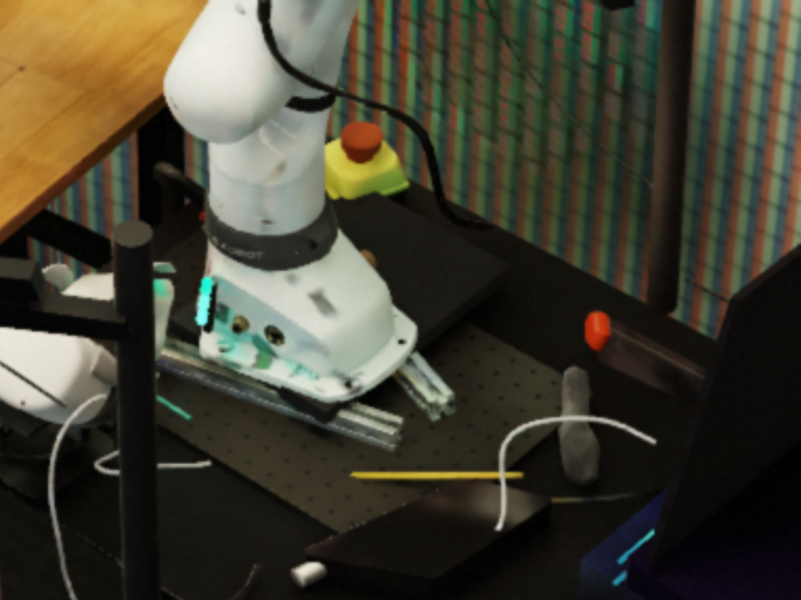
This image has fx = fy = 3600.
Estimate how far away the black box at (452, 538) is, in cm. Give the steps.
Actual span: about 21.0 cm
Endpoints: (346, 585), (546, 497)
Span in pixels = sqrt((546 - 346)^2 + (585 - 497)^2) = 219 px
Depth = focal length * actual span / span in pixels = 3600 * 21.0 / 219 = 345.2 cm
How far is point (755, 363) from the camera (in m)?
3.153
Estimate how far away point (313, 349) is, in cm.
345.4
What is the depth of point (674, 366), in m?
3.518
